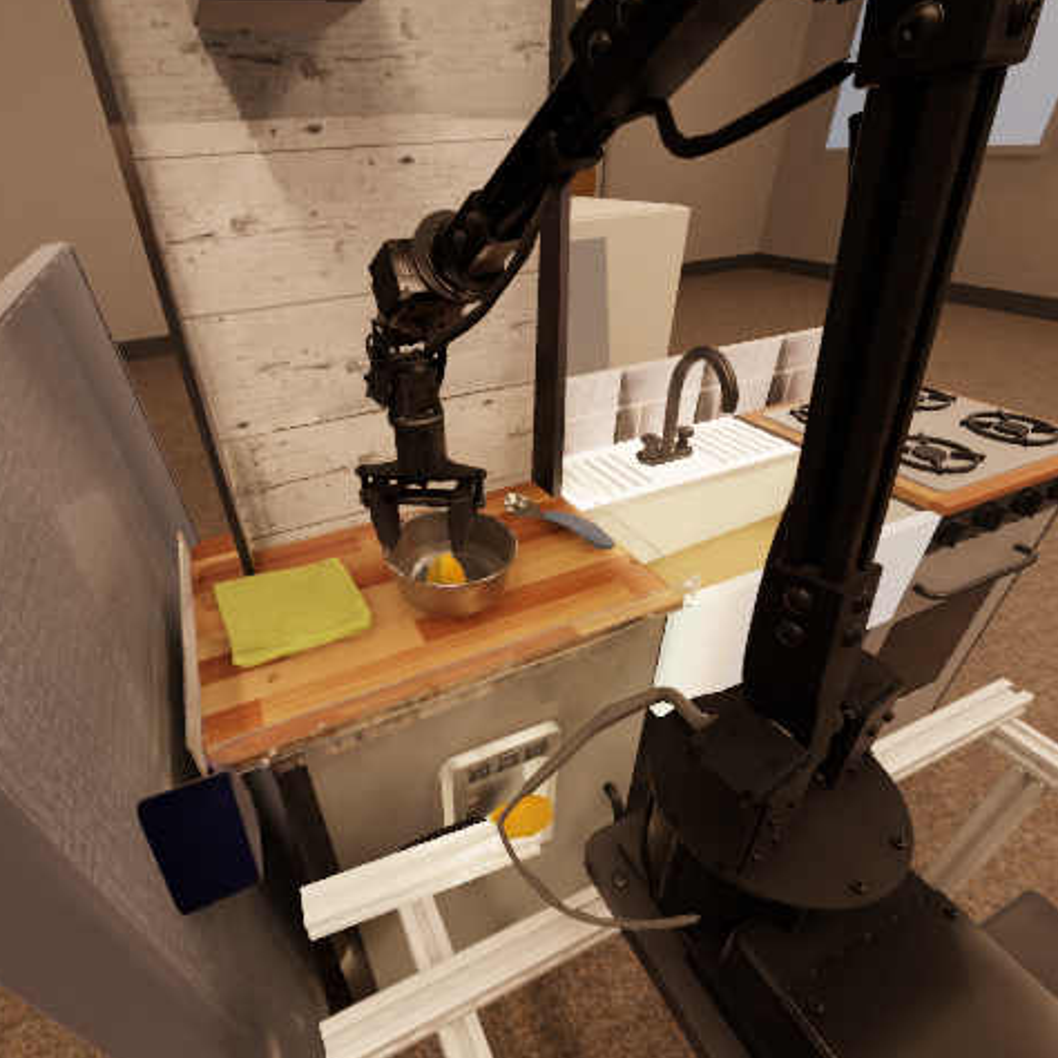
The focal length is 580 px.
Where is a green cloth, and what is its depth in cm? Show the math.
Location: (315, 597)
Edges: (225, 627), (358, 592)
Size in pixels = √((358 - 225)² + (627 - 592)²) = 138 px
True size ≈ 11.2 cm
Distance from the camera = focal length · true size / size in pixels = 580 · 11.2 / 138 = 47.1 cm
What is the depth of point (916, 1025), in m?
0.20
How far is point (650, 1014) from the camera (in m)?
0.69
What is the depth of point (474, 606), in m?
0.48
